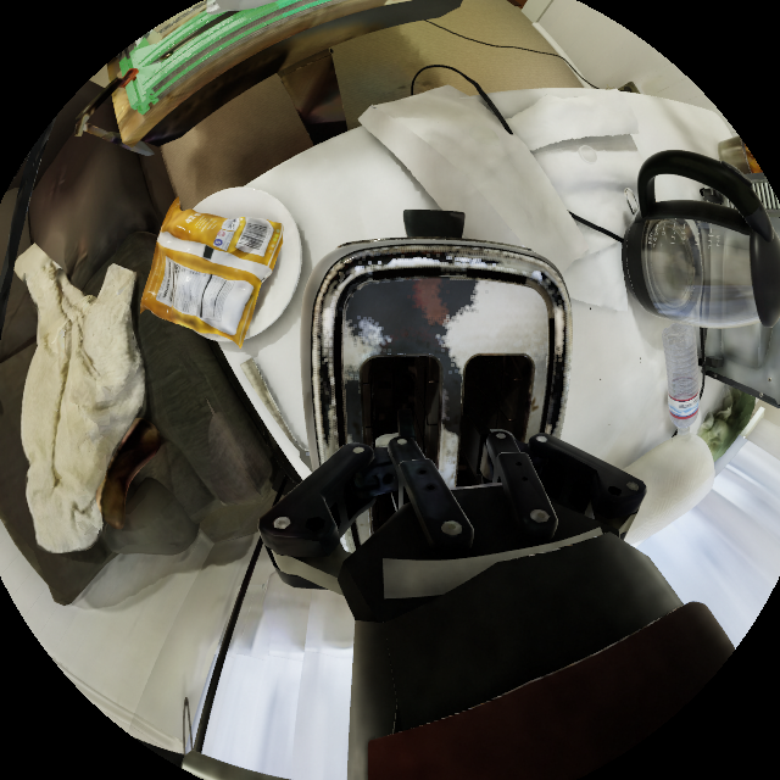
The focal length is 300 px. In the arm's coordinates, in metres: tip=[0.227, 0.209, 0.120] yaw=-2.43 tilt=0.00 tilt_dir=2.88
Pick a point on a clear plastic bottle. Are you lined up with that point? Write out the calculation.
Clear plastic bottle: pixel (677, 366)
Going straight down, the gripper lands at: (413, 372)
Error right in the picture ≈ 0.393 m
Error up in the picture ≈ 0.007 m
Picture right, in the arm's axes = (cos(yaw), sin(yaw)) = (cos(-2.43), sin(-2.43)) = (-0.757, -0.653)
Picture up, in the arm's axes = (-sin(yaw), cos(yaw)) = (0.653, -0.757)
Move = error right × picture right + error up × picture up = 0.393 × (-0.757, -0.653) + 0.007 × (0.653, -0.757) = (-0.293, -0.262) m
New position = tip + move = (0.227, 0.209) + (-0.293, -0.262) = (-0.066, -0.053) m
Length of the move = √((-0.293)² + (-0.262)²) = 0.393 m
Lined up (within 0.02 m)? 0.393 ≥ 0.02, so no
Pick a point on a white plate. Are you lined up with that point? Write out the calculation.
White plate: pixel (268, 311)
Going straight down, the gripper lands at: (413, 372)
Error right in the picture ≈ -0.146 m
Error up in the picture ≈ 0.062 m
Picture right, in the arm's axes = (cos(yaw), sin(yaw)) = (cos(-2.43), sin(-2.43)) = (-0.757, -0.653)
Picture up, in the arm's axes = (-sin(yaw), cos(yaw)) = (0.653, -0.757)
Move = error right × picture right + error up × picture up = -0.146 × (-0.757, -0.653) + 0.062 × (0.653, -0.757) = (0.151, 0.048) m
New position = tip + move = (0.227, 0.209) + (0.151, 0.048) = (0.378, 0.257) m
Length of the move = √(0.151² + 0.048²) = 0.158 m
Lined up (within 0.02 m)? 0.158 ≥ 0.02, so no
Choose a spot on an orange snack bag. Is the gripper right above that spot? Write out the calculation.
Orange snack bag: pixel (207, 291)
Going straight down, the gripper lands at: (413, 372)
Error right in the picture ≈ -0.203 m
Error up in the picture ≈ 0.091 m
Picture right, in the arm's axes = (cos(yaw), sin(yaw)) = (cos(-2.43), sin(-2.43)) = (-0.757, -0.653)
Picture up, in the arm's axes = (-sin(yaw), cos(yaw)) = (0.653, -0.757)
Move = error right × picture right + error up × picture up = -0.203 × (-0.757, -0.653) + 0.091 × (0.653, -0.757) = (0.213, 0.064) m
New position = tip + move = (0.227, 0.209) + (0.213, 0.064) = (0.440, 0.273) m
Length of the move = √(0.213² + 0.064²) = 0.222 m
Lined up (within 0.02 m)? 0.222 ≥ 0.02, so no
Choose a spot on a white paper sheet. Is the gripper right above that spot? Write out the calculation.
White paper sheet: pixel (510, 180)
Going straight down, the gripper lands at: (413, 372)
Error right in the picture ≈ 0.104 m
Error up in the picture ≈ 0.198 m
Picture right, in the arm's axes = (cos(yaw), sin(yaw)) = (cos(-2.43), sin(-2.43)) = (-0.757, -0.653)
Picture up, in the arm's axes = (-sin(yaw), cos(yaw)) = (0.653, -0.757)
Move = error right × picture right + error up × picture up = 0.104 × (-0.757, -0.653) + 0.198 × (0.653, -0.757) = (0.051, -0.218) m
New position = tip + move = (0.227, 0.209) + (0.051, -0.218) = (0.278, -0.009) m
Length of the move = √(0.051² + (-0.218)²) = 0.224 m
Lined up (within 0.02 m)? 0.224 ≥ 0.02, so no
